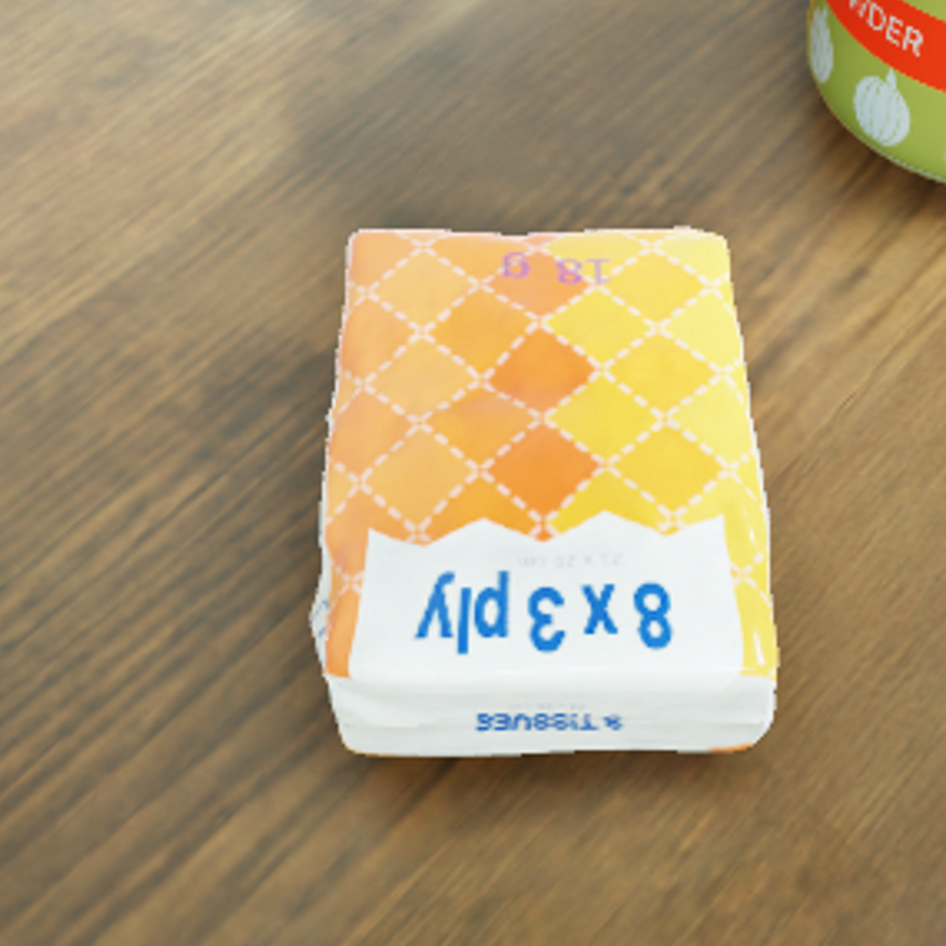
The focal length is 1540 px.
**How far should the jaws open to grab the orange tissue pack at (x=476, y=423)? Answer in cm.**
Approx. 5.4cm

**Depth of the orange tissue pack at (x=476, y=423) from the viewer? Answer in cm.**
Approx. 19.3cm

